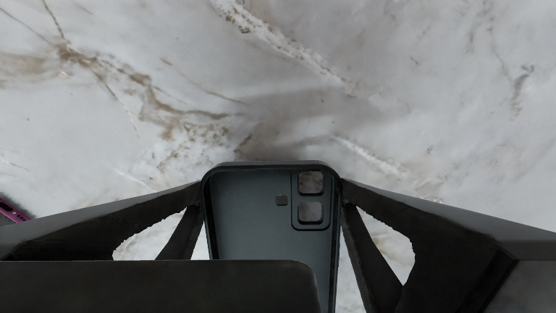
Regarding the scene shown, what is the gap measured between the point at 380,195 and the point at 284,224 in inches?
2.50

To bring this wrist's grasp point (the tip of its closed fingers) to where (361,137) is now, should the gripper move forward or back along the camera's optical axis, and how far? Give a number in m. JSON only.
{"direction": "forward", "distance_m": 0.028}

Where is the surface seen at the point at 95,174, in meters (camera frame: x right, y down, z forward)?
(-0.134, 0.013, 0.139)

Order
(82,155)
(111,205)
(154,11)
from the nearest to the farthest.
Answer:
(111,205) → (154,11) → (82,155)

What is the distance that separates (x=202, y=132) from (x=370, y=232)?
15.4 centimetres

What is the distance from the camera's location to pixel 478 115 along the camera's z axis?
134 millimetres

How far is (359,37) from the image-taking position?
12.0cm

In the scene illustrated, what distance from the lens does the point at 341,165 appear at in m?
0.14

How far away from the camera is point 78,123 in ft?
0.43

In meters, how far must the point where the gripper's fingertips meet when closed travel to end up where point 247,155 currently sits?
0.04

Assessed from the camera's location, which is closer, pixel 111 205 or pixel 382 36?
pixel 111 205

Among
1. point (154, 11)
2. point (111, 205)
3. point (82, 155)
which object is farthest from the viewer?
point (82, 155)

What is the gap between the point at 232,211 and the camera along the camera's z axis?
11.0 cm

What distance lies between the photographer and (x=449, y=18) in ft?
0.39

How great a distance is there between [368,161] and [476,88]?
86 mm

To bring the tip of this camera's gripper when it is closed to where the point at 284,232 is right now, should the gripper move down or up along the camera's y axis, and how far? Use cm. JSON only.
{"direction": "down", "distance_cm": 2.7}

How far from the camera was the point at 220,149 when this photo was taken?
137 millimetres

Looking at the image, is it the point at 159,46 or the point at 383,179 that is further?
the point at 383,179

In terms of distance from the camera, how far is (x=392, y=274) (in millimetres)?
75

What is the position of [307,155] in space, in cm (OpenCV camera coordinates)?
(2.2, -0.1, 13.9)

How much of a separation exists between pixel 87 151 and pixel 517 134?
0.31m

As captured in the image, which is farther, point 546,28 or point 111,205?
point 546,28

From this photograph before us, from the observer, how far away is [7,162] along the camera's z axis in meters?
0.14

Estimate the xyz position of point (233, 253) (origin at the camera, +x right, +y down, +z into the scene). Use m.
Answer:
(-0.028, 0.061, 0.118)

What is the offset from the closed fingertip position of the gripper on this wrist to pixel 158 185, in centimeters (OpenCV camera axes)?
(-8.7, 0.4, 3.4)

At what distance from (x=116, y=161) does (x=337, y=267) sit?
0.17 m

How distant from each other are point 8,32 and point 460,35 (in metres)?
0.28
